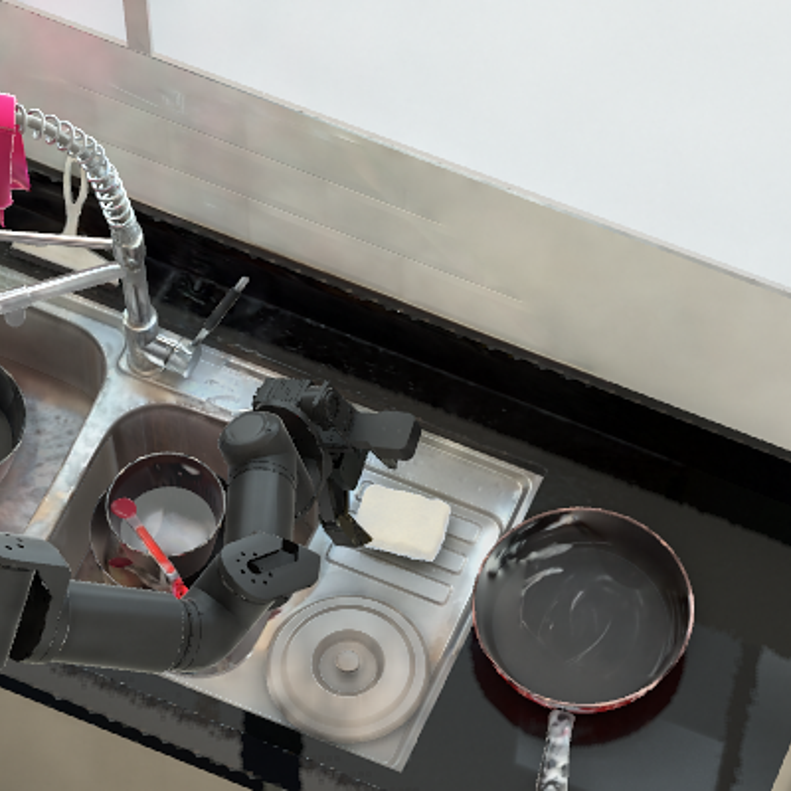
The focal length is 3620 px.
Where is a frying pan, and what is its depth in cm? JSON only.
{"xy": [568, 623], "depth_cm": 422.7}
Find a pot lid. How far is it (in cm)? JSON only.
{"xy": [335, 693], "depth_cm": 418.7}
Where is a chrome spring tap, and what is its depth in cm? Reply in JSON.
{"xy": [18, 301], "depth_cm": 416.1}
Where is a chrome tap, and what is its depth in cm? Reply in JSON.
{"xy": [161, 347], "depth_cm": 432.8}
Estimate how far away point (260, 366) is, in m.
4.401
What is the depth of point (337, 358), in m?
4.391
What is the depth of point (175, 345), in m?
4.328
